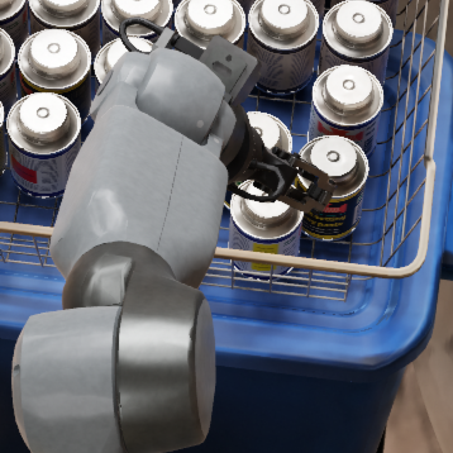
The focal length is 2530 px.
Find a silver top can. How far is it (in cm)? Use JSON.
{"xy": [291, 42], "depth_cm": 237.4}
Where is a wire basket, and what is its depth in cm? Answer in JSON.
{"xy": [430, 163], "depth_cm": 224.5}
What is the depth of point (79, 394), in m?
1.48
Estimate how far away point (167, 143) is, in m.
1.73
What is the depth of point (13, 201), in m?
2.37
